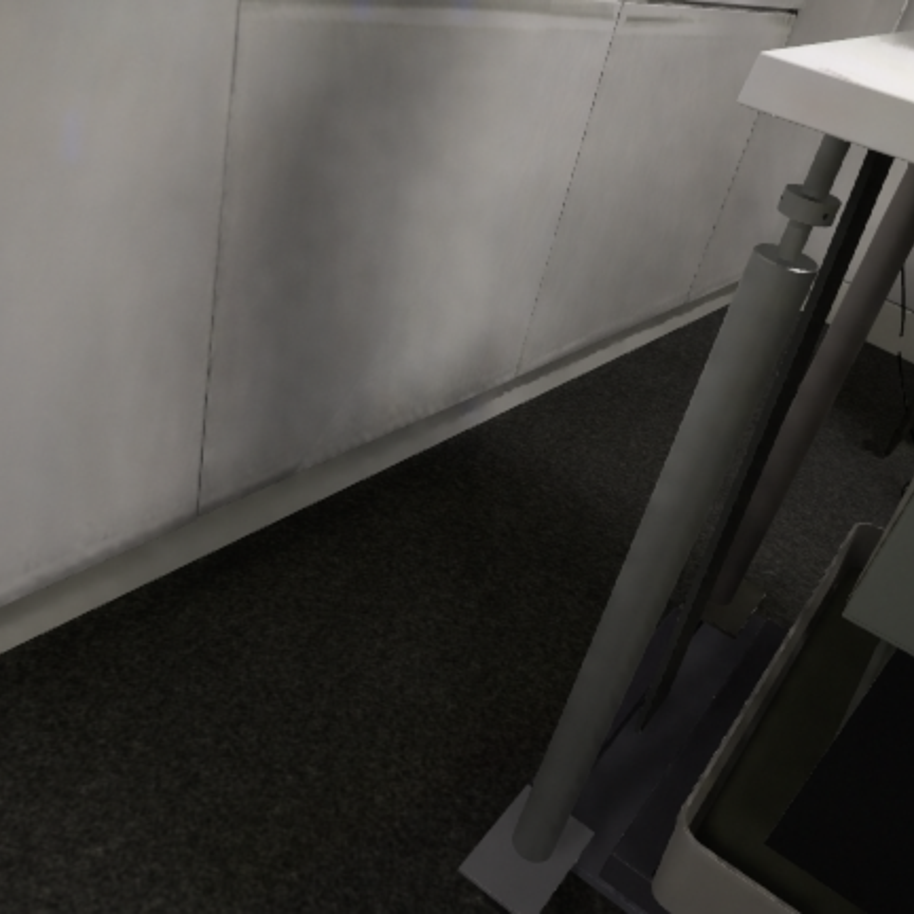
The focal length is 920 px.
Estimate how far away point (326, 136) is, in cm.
87.0
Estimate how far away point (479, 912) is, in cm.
84.3
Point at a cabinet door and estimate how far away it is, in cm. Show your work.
Location: (654, 153)
Opposite edges: (616, 333), (707, 6)
Span in the image = √((707 − 616)² + (333 − 6)²) = 339 px
Real span ≈ 54.8 cm
Depth = focal length × real span / span in the image = 920 × 54.8 / 339 = 148.7 cm
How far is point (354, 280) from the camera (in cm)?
101.2
